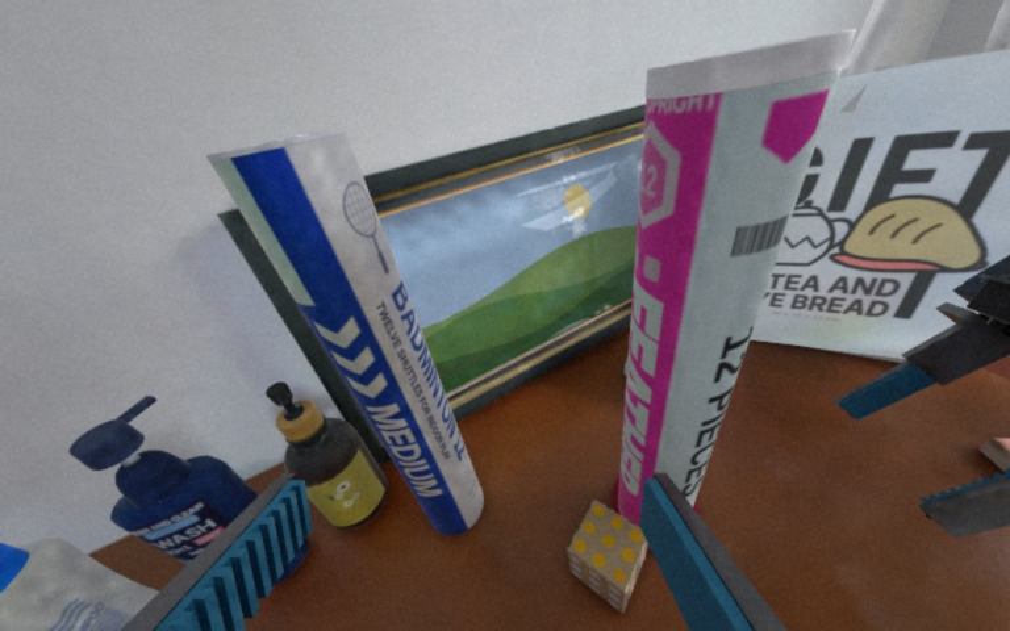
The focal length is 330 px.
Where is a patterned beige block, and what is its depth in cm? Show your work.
Location: (601, 559)
Edge pixels: (590, 588), (628, 519)
Span in the image = √((628 − 590)² + (588 − 519)²) = 79 px
True span ≈ 7.4 cm
Distance from the camera = focal length × true span ÷ span in the image = 330 × 7.4 ÷ 79 = 30.9 cm
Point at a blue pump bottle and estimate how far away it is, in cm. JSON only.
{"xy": [191, 488], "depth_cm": 27.3}
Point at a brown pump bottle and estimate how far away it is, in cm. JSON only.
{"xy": [312, 437], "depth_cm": 32.7}
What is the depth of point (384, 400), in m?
0.245
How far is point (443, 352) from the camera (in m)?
0.461
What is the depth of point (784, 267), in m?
0.462
